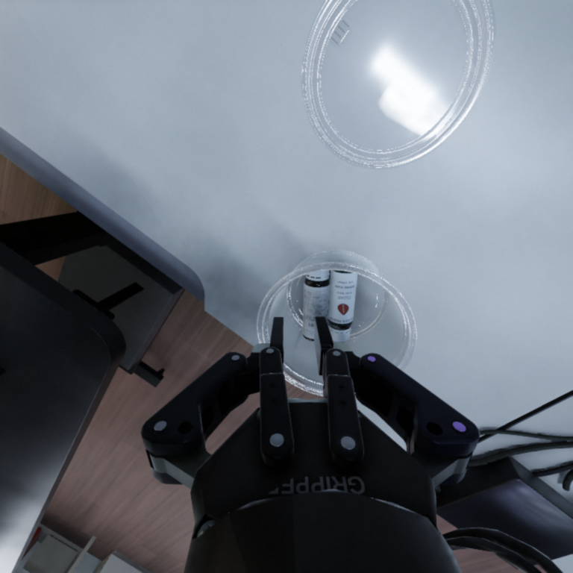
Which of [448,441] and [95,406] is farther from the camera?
[95,406]

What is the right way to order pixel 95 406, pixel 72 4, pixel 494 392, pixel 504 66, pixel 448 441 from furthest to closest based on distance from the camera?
pixel 95 406
pixel 494 392
pixel 72 4
pixel 504 66
pixel 448 441

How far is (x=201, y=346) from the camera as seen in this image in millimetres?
1291

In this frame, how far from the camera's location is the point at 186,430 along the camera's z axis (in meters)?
0.111

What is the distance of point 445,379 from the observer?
0.281 meters

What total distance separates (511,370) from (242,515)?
0.995 ft

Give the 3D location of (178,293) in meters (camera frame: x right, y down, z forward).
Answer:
(-0.401, 0.026, 1.013)

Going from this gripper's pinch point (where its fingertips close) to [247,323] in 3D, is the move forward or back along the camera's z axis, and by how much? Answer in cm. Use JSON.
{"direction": "forward", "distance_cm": 10.6}

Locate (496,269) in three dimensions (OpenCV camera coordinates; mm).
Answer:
(177, -14, 230)

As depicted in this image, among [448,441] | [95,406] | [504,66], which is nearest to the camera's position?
[448,441]

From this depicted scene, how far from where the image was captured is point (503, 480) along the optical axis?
282 millimetres

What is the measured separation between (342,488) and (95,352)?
0.950ft

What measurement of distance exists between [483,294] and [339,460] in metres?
0.220

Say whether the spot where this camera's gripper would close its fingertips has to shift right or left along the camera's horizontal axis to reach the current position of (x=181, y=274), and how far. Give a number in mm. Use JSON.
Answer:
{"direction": "left", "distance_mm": 124}

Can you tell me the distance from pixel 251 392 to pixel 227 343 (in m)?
1.149

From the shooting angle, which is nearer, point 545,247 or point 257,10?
point 257,10

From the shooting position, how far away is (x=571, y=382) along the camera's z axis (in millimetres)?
256

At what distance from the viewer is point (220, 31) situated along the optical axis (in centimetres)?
20.3

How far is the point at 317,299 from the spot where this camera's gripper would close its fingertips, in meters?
0.055

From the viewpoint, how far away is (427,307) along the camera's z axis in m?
0.255

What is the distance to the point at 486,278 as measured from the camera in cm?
23.4

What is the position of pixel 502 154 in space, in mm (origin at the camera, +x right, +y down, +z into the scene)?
(157, -96, 198)

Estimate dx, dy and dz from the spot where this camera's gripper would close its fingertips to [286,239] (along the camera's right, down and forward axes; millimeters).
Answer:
(-10, -76, 58)

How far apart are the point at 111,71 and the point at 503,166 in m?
0.321

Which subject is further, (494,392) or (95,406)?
(95,406)

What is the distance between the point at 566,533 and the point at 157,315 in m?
1.067

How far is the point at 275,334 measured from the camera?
0.171 m
